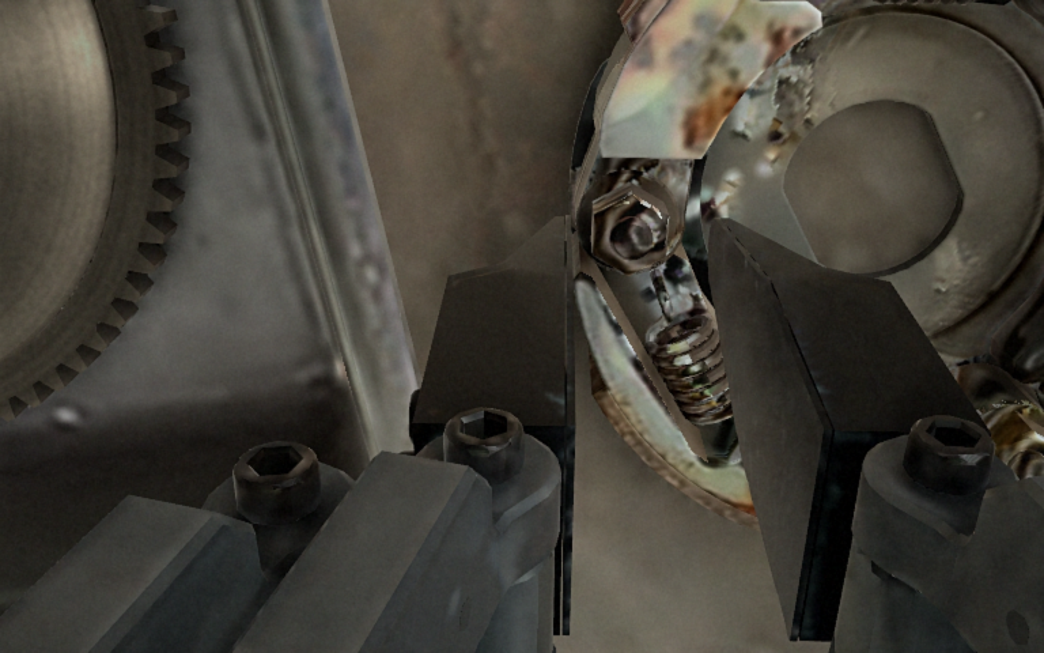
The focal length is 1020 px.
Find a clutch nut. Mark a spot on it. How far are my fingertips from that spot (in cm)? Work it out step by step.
Where the fingertips would meet: pixel (638, 236), depth ~ 13.2 cm
Clutch nut: pixel (627, 222), depth ~ 13.4 cm
Forward = object depth - fingertip depth = 13.4 - 13.2 = 0.2 cm
Right of the fingertips ~ -0.1 cm
Down from the fingertips ~ -0.2 cm
Total distance = sqrt(forward**2 + right**2 + down**2) = sqrt(0.2**2 + (-0.1)**2 + (-0.2)**2) = 0.3 cm
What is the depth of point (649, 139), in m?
0.133
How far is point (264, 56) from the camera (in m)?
0.117
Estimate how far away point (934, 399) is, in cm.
7.7
